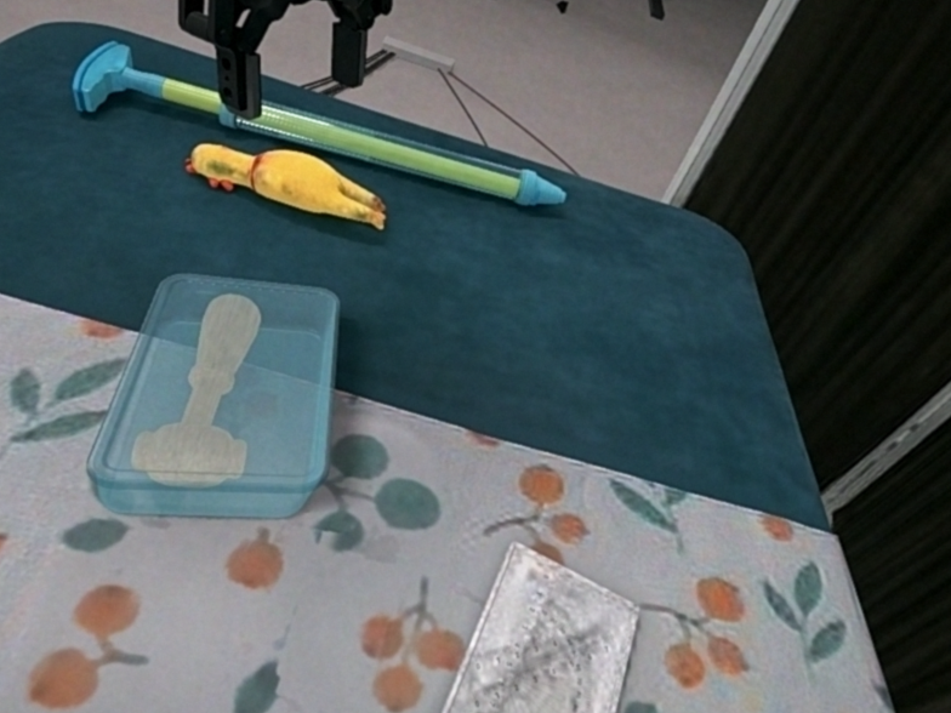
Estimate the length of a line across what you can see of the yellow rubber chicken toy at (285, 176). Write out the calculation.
Physical size ~ 14.3 cm
Edges: (191, 152), (380, 201)
Size in pixels = sqrt((380 - 191)**2 + (201 - 152)**2) = 195 px
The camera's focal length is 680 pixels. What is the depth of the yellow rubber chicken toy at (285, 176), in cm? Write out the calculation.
Depth = focal length * physical size / size in pixels = 680 * 14.3 / 195 = 49.9 cm
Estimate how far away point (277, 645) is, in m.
0.311
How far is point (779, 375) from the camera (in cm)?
58.1
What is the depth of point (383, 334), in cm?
47.3
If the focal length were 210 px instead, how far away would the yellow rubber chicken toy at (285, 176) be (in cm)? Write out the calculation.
Depth = focal length * physical size / size in pixels = 210 * 14.3 / 195 = 15.4 cm
